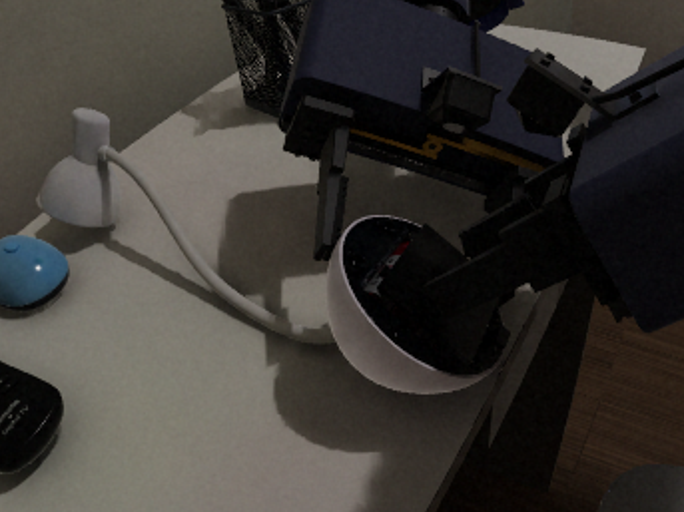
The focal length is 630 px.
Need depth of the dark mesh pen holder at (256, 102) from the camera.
The camera sees the dark mesh pen holder at (256, 102) at a depth of 54.2 centimetres.
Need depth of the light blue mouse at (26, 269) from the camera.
The camera sees the light blue mouse at (26, 269) at a depth of 36.0 centimetres.
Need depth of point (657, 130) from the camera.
The camera sees point (657, 130) at a depth of 15.3 centimetres.
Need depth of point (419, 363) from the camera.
The camera sees point (419, 363) at a depth of 23.4 centimetres.
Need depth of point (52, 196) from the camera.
The camera sees point (52, 196) at a depth of 39.6 centimetres.
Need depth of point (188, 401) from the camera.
The camera sees point (188, 401) at a depth of 29.7 centimetres.
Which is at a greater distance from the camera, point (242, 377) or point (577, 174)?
Between point (577, 174) and point (242, 377), the one that lies farther from the camera is point (242, 377).
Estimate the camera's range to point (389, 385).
In this image, the depth of point (389, 385) is roughly 25.6 centimetres.
